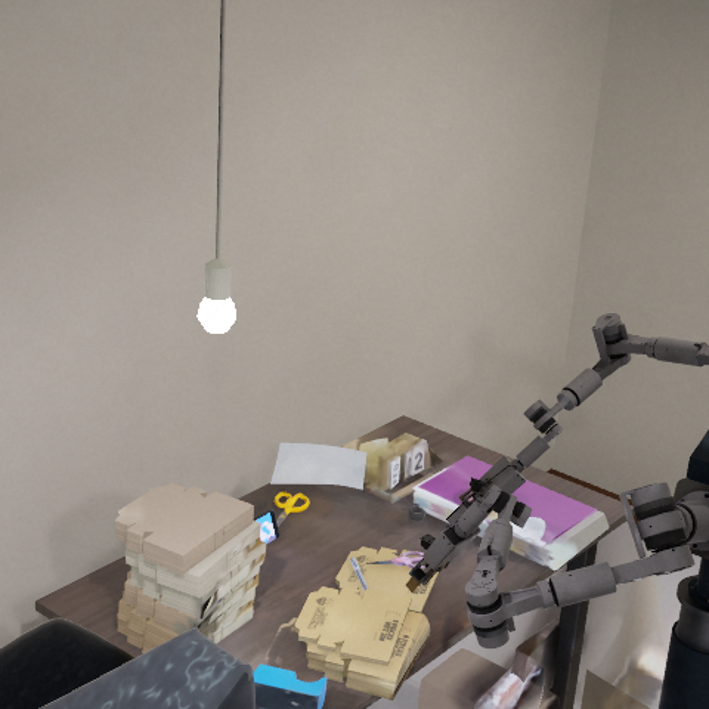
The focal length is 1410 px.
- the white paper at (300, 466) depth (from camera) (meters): 3.8
